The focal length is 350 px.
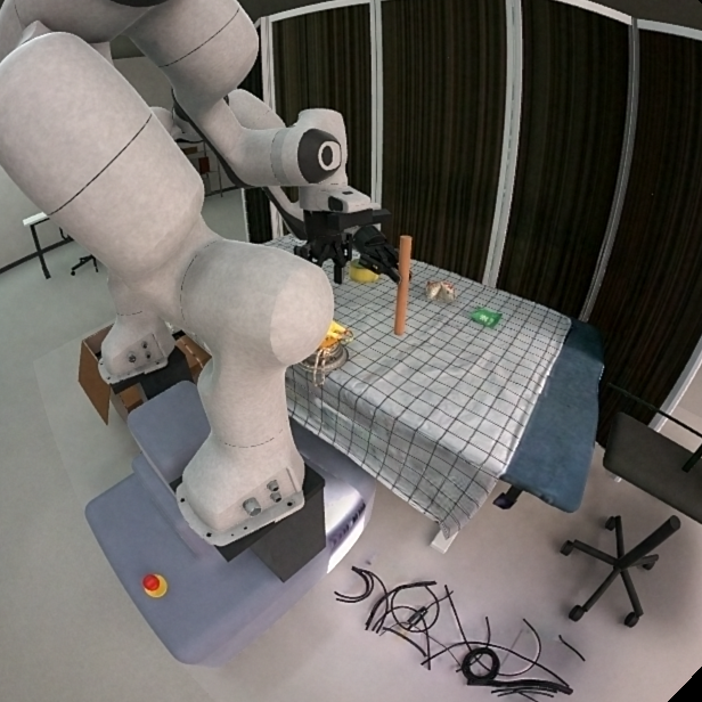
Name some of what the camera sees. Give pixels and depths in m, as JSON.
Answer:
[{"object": "office chair", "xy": [664, 479], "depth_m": 0.685}, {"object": "wooden stick", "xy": [403, 254], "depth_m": 0.715}]

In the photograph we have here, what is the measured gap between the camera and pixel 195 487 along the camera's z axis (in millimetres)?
433

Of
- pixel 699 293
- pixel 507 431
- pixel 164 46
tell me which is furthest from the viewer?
pixel 699 293

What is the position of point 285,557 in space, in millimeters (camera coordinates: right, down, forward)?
(-123, 417, 603)

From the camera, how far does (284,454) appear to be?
46.3 cm

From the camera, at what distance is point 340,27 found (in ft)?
3.102

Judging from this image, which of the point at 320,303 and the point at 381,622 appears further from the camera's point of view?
the point at 381,622

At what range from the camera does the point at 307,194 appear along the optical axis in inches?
21.40

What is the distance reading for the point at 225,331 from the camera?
0.284 m

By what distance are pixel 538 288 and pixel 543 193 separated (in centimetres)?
36.2

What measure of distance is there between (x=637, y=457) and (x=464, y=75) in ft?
4.341

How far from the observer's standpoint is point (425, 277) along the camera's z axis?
3.947 feet

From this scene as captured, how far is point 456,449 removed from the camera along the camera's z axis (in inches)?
24.10

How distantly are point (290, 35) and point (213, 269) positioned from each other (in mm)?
1477

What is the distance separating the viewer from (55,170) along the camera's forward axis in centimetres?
12.8

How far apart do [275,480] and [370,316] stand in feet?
2.008

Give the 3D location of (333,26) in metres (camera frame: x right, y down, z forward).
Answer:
(-0.037, -1.286, 0.950)

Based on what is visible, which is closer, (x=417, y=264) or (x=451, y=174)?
(x=451, y=174)
